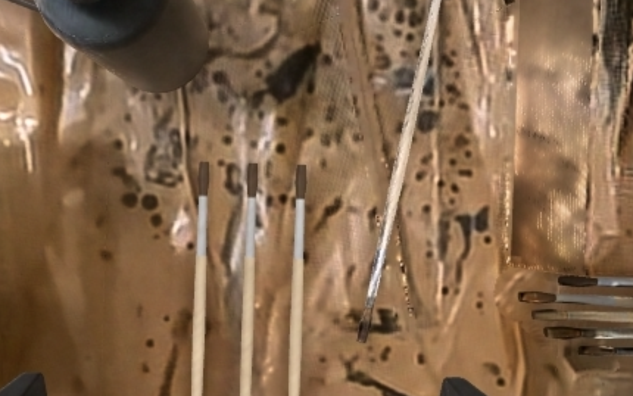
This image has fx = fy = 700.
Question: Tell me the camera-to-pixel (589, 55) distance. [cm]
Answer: about 26.7 centimetres

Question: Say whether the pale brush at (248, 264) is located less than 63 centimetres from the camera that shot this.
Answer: yes

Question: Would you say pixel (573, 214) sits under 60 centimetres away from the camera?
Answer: yes

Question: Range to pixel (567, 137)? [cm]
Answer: about 28.0 centimetres

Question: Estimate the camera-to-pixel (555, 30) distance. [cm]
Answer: about 29.7 centimetres

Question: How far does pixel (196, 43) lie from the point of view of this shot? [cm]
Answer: about 28.9 centimetres

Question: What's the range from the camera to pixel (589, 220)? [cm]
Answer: about 26.1 centimetres

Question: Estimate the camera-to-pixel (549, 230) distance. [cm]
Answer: about 29.1 centimetres

